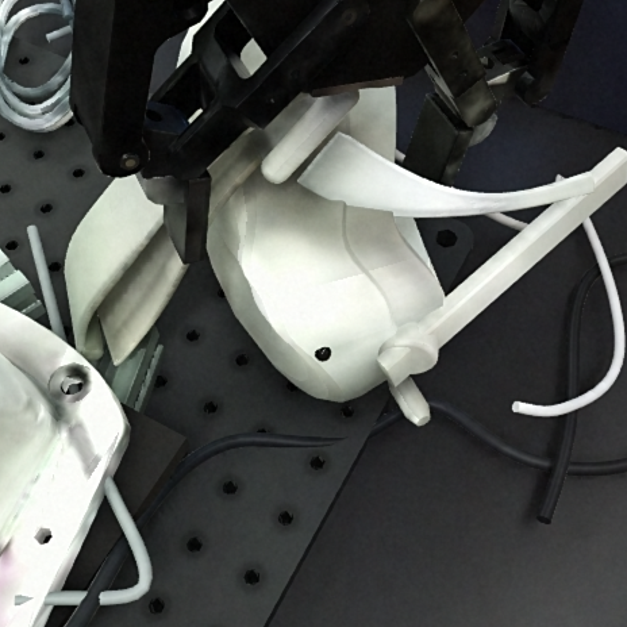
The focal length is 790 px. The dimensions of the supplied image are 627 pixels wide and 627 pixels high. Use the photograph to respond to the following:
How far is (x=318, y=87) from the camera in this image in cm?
21.7

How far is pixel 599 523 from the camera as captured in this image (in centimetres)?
31.5

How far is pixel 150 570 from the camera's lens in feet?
0.861

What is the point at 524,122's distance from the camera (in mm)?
428

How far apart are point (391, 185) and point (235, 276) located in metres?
0.078

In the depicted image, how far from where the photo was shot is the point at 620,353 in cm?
32.9

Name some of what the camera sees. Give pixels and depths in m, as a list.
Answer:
- white vr headset [365,322]: 0.255 m

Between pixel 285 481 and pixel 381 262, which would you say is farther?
pixel 285 481

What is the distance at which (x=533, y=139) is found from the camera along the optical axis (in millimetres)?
422

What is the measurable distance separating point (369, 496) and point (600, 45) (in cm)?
24.6

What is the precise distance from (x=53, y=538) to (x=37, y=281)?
0.456ft

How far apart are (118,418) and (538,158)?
259mm

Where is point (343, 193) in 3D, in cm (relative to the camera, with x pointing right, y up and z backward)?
(1.0, 4.0, -26.1)

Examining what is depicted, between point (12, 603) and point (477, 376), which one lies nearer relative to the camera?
point (12, 603)

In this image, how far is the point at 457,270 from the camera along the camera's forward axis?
1.191ft

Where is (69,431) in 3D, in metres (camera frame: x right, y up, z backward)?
(-0.087, -0.042, -0.282)

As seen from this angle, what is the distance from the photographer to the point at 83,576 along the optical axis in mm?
264

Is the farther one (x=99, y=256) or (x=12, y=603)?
(x=99, y=256)
